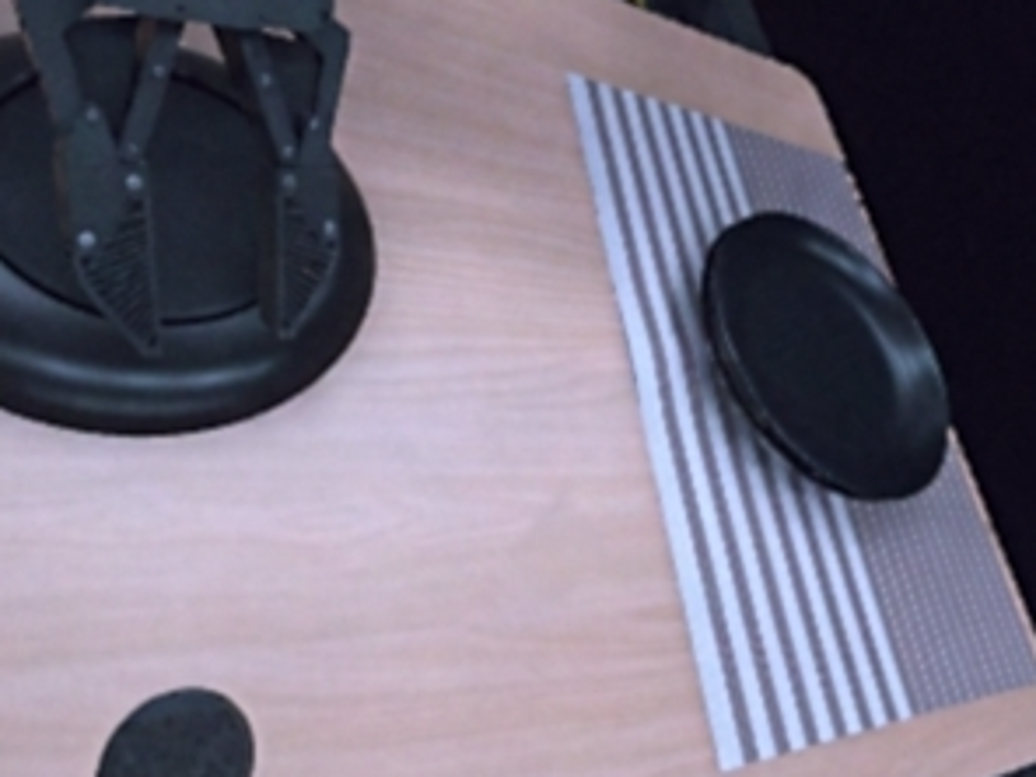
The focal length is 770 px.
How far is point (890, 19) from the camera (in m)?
1.496
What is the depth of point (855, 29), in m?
1.556
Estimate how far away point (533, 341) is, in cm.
43.1
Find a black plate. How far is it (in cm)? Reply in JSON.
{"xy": [827, 306], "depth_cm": 55.4}
